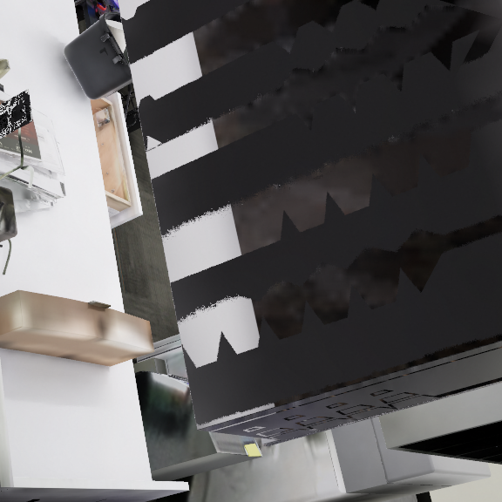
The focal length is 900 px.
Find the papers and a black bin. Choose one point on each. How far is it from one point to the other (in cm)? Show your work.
Papers: pixel (50, 153), depth ≈ 203.8 cm
Black bin: pixel (107, 71), depth ≈ 238.7 cm
Offset across the image ≈ 27.9 cm
Depth offset = 238.7 − 203.8 = 34.9 cm
Distance = √(offset across the image² + depth offset²) = √(27.9² + 34.9²) = 44.7 cm
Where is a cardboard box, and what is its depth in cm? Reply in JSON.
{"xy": [125, 338], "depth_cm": 197.7}
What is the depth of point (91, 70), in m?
2.408
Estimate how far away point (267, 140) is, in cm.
142.3
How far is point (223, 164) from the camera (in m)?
1.459
